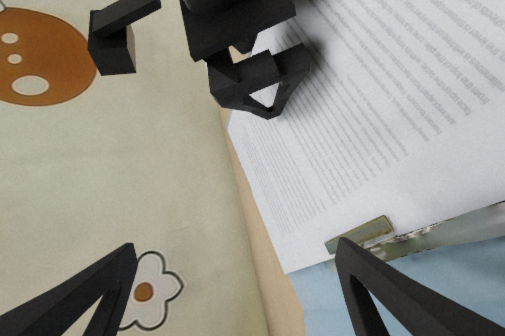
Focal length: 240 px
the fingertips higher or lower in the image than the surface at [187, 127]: lower
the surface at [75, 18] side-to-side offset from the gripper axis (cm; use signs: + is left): 22.8
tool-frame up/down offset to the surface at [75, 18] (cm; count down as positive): -12.0
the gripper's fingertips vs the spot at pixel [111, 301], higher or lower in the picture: higher
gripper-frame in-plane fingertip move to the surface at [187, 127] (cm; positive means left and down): 8.5, 3.2
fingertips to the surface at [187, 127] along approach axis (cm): 29.2
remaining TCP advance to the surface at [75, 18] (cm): 30.5
